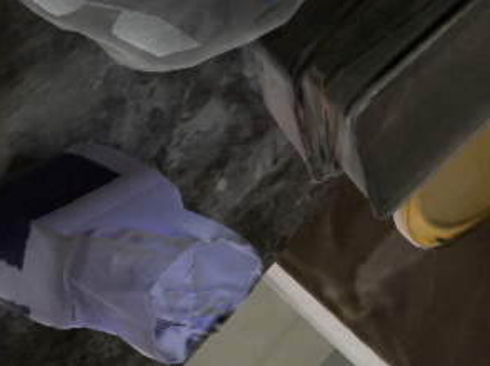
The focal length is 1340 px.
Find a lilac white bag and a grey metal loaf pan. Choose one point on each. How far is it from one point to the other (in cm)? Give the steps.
Lilac white bag: at (64, 267), depth: about 88.0 cm
Grey metal loaf pan: at (439, 60), depth: about 103.9 cm
Offset across the image: about 30.0 cm
Depth offset = 103.9 - 88.0 = 15.9 cm
Distance = sqrt(offset across the image^2 + depth offset^2) = sqrt(30.0^2 + 15.9^2) = 34.0 cm
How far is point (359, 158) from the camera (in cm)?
91.5
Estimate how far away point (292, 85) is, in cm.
91.3
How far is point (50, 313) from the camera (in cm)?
92.5
